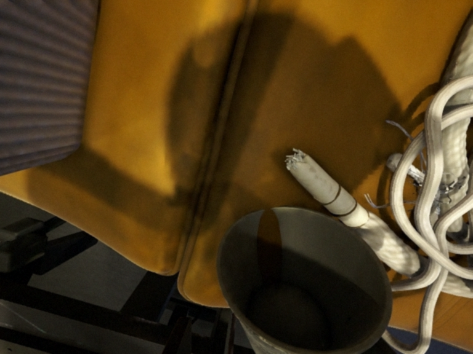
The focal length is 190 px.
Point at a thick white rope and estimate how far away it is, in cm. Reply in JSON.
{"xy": [334, 199], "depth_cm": 10.1}
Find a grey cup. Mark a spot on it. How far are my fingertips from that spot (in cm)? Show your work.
Where the fingertips would meet: pixel (265, 323), depth ≈ 10.4 cm
Grey cup: pixel (343, 279), depth ≈ 10.1 cm
Forward = object depth - fingertip depth = 10.1 - 10.4 = -0.3 cm
Right of the fingertips ≈ 4.2 cm
Down from the fingertips ≈ -2.7 cm
Total distance = sqrt(forward^2 + right^2 + down^2) = sqrt((-0.3)^2 + 4.2^2 + (-2.7)^2) = 5.0 cm
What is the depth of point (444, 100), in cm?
9.1
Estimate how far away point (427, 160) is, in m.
0.095
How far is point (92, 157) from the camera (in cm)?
13.0
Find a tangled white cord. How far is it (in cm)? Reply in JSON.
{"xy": [430, 240], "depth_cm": 11.1}
